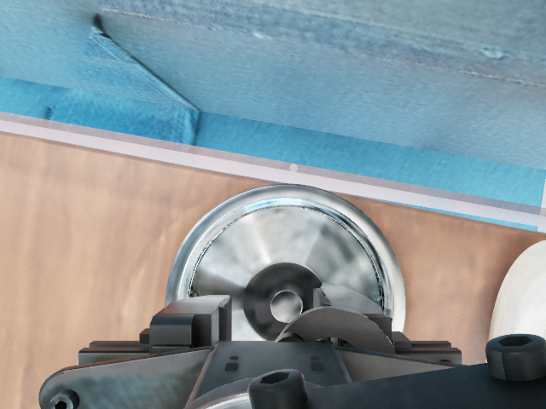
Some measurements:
**Which direction along each gripper axis, and how far, to get the fingertips on the point at (513, 134)? Reply in plain English.**
20.2 cm to the right, 10.6 cm up and 21.3 cm forward to reach the point at (513, 134).

**What is the current distance between the fingertips and the point at (2, 34)? Answer in a sentence.**
It's 34.0 cm.

**What would it take, sideways and vertically, for the arm to point at the point at (537, 102)? Answer in a sentence.**
The offset is 18.8 cm to the right and 11.9 cm up.

